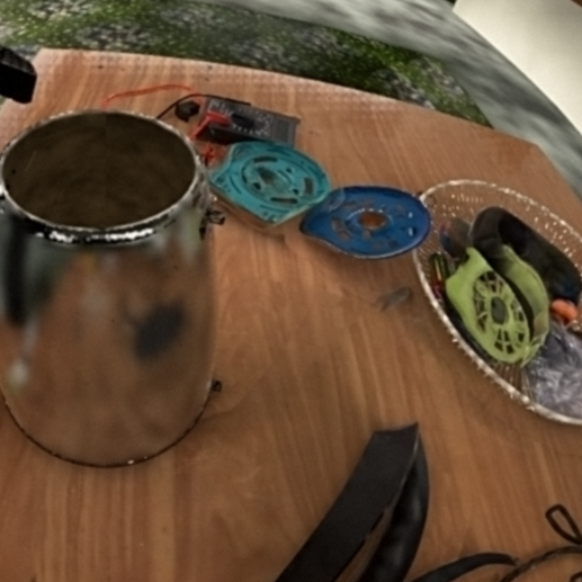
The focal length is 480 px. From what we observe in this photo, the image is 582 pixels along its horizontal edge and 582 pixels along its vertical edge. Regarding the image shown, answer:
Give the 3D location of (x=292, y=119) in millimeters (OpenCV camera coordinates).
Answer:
(3, -218, 580)

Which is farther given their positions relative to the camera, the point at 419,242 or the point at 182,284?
the point at 419,242

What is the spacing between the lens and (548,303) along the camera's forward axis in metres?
0.47

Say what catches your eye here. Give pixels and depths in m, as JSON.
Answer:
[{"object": "blue fan motor cover", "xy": [381, 223], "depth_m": 0.479}]

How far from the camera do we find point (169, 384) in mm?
242

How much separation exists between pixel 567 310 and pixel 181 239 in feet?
1.36

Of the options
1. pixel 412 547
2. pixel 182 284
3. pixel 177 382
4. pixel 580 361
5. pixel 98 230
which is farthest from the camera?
pixel 580 361

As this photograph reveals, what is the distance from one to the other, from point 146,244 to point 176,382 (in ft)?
0.31

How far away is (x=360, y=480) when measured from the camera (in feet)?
1.02

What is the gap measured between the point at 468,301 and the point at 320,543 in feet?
0.90

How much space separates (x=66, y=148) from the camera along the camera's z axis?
239 mm

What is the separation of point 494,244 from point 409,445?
0.910 feet

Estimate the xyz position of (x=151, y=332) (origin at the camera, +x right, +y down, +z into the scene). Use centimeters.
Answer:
(-6.3, 1.9, 20.9)

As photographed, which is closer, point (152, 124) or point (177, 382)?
point (152, 124)

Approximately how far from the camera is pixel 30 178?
0.775 feet

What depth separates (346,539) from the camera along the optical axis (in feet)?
0.87

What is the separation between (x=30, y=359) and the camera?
7.98 inches

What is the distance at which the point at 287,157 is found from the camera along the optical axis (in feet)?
1.73
